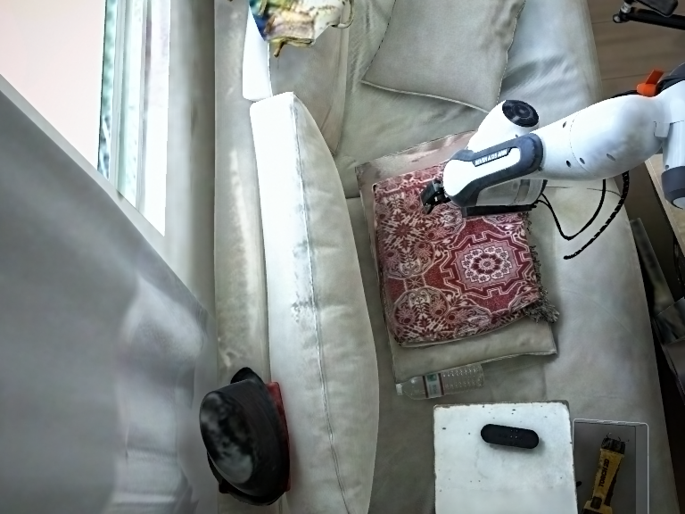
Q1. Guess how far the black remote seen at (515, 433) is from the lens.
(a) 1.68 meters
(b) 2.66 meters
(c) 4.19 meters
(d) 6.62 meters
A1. a

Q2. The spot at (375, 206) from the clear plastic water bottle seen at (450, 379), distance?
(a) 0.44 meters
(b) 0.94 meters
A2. a

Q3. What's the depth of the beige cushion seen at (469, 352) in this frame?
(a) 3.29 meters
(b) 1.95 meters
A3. b

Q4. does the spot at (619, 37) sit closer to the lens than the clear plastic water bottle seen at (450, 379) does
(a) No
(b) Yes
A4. a

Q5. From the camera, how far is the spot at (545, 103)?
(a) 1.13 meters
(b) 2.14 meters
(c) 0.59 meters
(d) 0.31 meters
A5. b

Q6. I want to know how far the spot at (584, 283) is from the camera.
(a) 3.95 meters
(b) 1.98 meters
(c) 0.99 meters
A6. b

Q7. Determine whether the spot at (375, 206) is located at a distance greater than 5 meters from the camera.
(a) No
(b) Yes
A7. a

